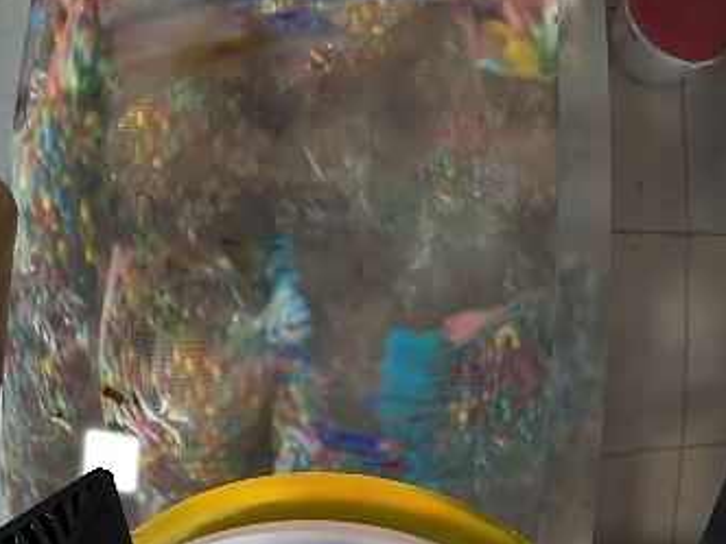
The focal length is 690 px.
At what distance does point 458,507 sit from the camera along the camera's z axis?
6.67 inches

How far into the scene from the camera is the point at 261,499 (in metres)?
0.168

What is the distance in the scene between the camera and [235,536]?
0.499ft

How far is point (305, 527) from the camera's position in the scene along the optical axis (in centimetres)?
15.3
